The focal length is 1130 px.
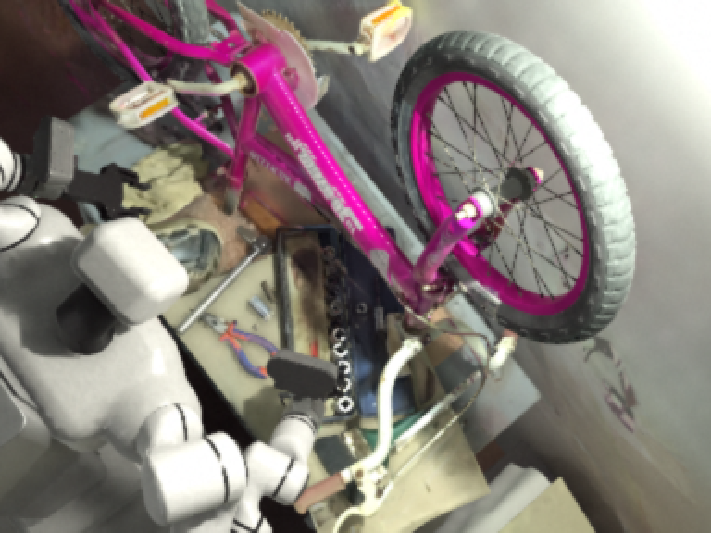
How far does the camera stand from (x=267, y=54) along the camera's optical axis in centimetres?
163.1

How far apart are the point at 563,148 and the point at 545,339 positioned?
305 mm

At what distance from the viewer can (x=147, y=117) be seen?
165.7 centimetres

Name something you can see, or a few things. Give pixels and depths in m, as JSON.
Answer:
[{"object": "silver socket wrench", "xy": [258, 247], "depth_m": 1.925}]

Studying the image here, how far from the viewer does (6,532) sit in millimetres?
2245

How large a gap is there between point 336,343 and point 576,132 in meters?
0.795

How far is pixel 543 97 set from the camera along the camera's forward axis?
1.232m

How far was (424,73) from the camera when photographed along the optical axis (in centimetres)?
139.1

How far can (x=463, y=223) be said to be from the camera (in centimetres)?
139.5

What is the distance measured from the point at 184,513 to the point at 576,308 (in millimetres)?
514

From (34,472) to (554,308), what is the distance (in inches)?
28.09

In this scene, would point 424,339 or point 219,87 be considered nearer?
point 219,87

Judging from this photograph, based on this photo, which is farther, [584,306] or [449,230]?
[449,230]

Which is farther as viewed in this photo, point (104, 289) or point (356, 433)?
point (356, 433)

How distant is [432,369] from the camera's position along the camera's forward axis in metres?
1.947

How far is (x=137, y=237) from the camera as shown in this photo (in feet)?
4.269

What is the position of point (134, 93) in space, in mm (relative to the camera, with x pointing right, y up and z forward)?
(-330, 258, 1697)

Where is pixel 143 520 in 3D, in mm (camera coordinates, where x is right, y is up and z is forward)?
(-425, -511, 2284)
